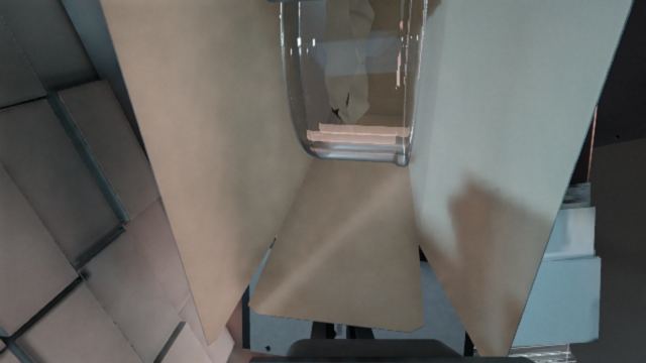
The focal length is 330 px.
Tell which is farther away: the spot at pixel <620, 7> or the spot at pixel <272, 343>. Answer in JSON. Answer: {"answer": "spot at pixel <272, 343>"}
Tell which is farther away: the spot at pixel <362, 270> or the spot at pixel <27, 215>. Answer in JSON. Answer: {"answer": "spot at pixel <27, 215>"}
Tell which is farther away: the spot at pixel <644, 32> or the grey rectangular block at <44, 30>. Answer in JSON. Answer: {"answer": "spot at pixel <644, 32>"}
